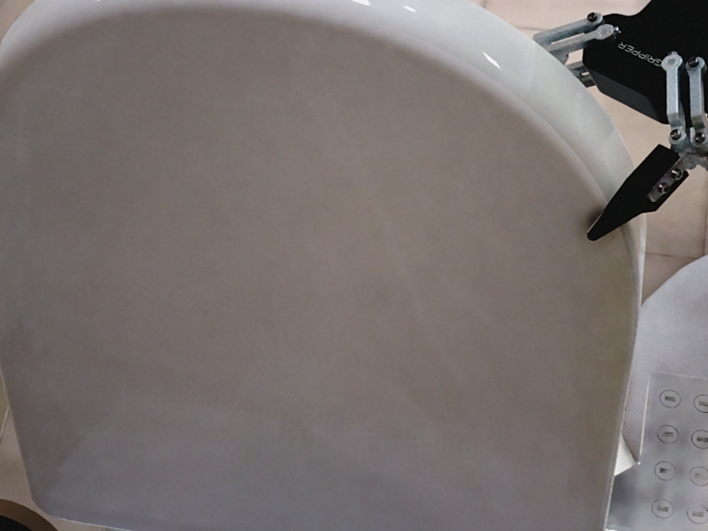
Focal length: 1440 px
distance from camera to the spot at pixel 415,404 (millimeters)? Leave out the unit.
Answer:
863
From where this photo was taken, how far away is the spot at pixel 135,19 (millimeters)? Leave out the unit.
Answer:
693
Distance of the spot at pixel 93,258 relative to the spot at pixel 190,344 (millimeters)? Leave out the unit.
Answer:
80
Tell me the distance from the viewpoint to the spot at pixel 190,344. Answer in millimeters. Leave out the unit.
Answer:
868
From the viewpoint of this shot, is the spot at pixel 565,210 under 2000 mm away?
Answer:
yes
